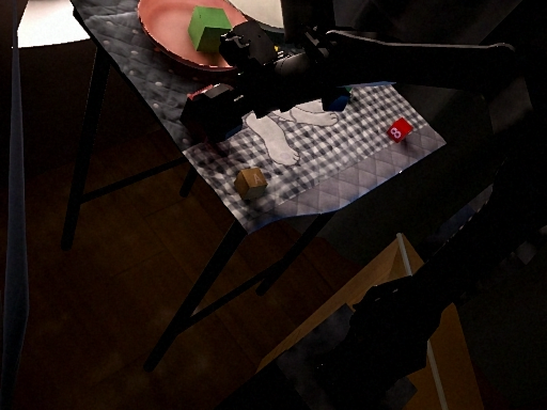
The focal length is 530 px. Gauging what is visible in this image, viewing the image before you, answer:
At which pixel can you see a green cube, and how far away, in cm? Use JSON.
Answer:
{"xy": [203, 29], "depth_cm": 82.0}

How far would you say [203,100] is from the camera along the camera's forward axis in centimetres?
60.9

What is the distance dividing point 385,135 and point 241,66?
0.395 metres

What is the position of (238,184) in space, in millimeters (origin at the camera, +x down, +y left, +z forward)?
(-29, 48, 722)

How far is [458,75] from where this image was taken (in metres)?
0.430

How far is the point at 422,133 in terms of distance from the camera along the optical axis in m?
0.990

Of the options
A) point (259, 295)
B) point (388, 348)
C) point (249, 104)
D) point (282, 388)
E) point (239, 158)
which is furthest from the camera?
point (259, 295)

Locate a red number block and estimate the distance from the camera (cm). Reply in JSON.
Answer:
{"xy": [402, 130], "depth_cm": 92.0}

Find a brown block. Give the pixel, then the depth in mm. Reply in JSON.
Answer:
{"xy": [254, 183], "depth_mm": 708}

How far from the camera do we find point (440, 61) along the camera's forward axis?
0.443 meters

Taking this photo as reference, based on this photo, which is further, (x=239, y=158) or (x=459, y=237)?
(x=239, y=158)

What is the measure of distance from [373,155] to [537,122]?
0.538 metres

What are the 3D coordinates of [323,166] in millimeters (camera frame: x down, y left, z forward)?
(-61, -78, 828)

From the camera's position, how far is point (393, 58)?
48.5 centimetres

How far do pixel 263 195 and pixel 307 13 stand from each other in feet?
0.855

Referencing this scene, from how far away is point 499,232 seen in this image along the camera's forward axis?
418 mm

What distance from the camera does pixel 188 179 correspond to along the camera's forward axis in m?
1.576

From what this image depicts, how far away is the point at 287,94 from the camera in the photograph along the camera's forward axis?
0.617 metres

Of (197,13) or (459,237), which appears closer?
(459,237)

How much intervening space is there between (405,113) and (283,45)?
26.4 centimetres
